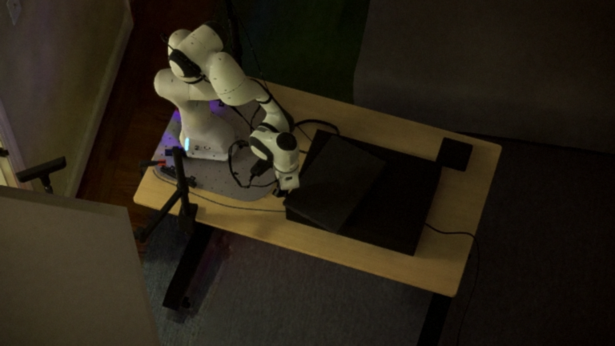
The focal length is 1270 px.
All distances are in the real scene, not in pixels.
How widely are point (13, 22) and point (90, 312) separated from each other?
51.16 inches

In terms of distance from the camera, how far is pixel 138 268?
3479 millimetres

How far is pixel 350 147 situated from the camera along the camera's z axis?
15.093 feet

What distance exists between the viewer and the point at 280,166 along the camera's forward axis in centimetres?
427.3

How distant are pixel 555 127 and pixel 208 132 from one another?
1.578 m

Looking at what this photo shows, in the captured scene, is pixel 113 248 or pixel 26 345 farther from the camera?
pixel 26 345

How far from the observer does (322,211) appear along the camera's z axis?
4.461 meters

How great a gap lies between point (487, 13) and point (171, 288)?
5.876 feet

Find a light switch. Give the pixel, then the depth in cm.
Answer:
(16,10), 455.7 cm

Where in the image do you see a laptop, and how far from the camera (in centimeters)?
(345, 170), 454.9 centimeters

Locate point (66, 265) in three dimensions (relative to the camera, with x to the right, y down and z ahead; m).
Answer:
(-0.669, 0.257, 3.526)

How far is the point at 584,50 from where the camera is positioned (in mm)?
5367

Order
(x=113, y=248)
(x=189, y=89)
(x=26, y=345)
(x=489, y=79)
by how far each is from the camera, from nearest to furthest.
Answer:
(x=113, y=248), (x=26, y=345), (x=189, y=89), (x=489, y=79)

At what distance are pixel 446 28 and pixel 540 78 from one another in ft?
1.514

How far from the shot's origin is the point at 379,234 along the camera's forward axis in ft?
14.555

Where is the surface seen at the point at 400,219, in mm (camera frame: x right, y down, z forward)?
(328, 162, 4467)

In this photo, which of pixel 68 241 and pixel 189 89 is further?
pixel 189 89

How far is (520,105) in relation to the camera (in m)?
5.264

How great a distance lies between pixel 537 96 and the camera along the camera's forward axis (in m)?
5.249
